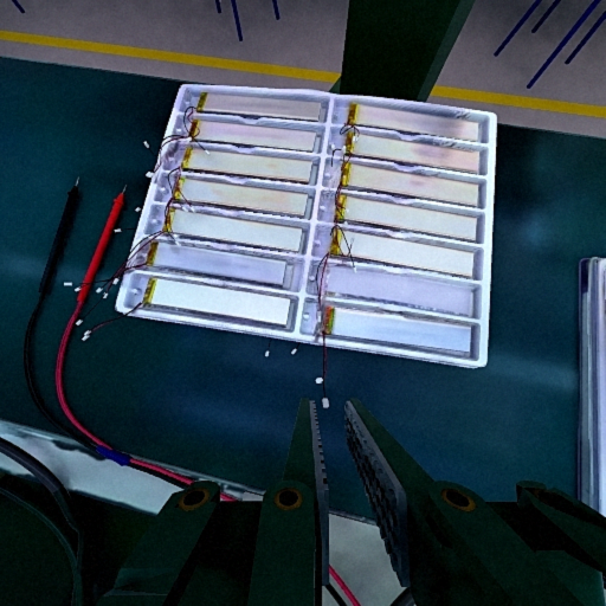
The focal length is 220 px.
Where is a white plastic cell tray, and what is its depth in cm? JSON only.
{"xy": [303, 326], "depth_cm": 18.8}
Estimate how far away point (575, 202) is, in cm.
21.0
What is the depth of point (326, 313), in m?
0.184
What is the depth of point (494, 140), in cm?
20.6
